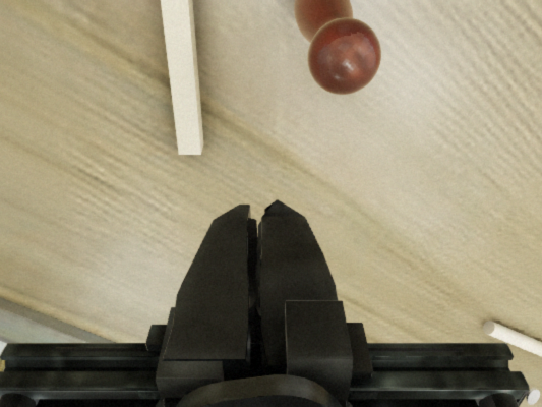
The vector from the light wooden square stick at 187,125 to the light wooden round stick at 491,328 has a length of 21.7 cm.
The vector from pixel 8,213 to pixel 445,41 has a length of 21.5 cm.
The vector from pixel 324,316 to pixel 116,293 has a length of 20.1 cm.
The vector from pixel 301,364 to pixel 498,311 has a length of 23.7 cm.
In this photo, of the light wooden round stick at 491,328 and pixel 8,213, the one closer to the camera is pixel 8,213.
